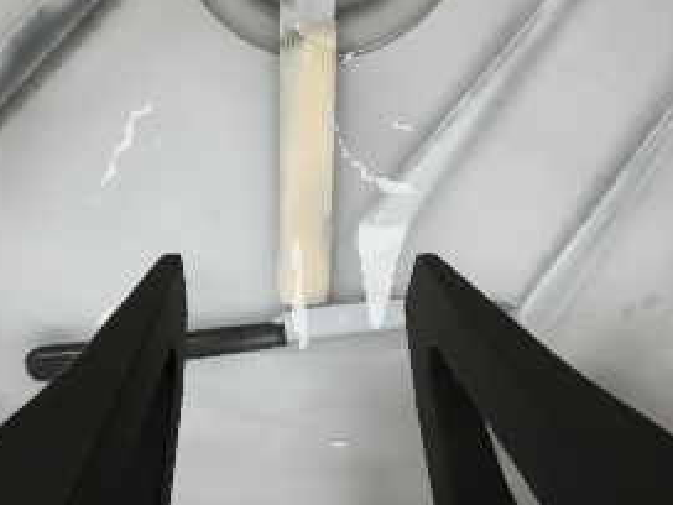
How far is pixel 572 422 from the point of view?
0.06 m

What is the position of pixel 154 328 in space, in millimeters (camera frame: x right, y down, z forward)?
(-24, 9, 67)

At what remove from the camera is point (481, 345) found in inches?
2.75

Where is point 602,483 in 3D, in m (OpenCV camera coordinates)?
(0.021, 0.019, 0.050)

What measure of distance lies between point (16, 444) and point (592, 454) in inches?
1.99

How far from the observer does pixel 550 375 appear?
63 millimetres

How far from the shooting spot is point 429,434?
90 mm

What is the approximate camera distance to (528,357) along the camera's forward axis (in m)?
0.07

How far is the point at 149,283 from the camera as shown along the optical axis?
3.00 inches

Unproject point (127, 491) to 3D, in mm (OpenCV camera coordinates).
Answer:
(-30, 33, 75)

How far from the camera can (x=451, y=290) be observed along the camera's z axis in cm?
8.0

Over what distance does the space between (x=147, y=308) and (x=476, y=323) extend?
0.04 metres

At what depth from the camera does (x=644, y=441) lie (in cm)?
5.5

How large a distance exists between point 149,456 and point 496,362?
0.161 ft

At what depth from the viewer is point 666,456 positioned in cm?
5.3
